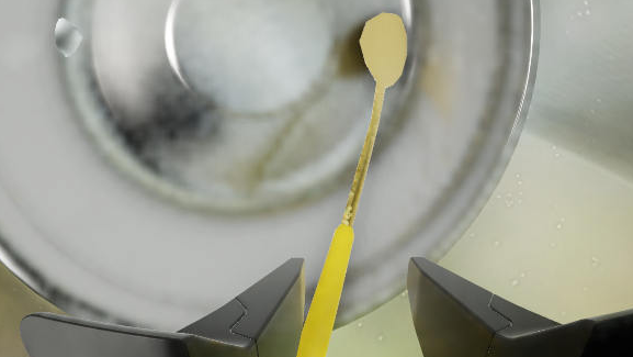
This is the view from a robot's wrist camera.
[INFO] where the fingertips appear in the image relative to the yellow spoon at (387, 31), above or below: below
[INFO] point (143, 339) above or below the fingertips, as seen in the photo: below
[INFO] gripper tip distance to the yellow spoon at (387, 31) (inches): 5.2
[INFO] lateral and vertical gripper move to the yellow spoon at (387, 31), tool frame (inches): right 0.9 / up 3.4
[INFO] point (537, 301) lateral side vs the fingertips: right
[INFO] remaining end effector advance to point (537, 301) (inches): 0.8
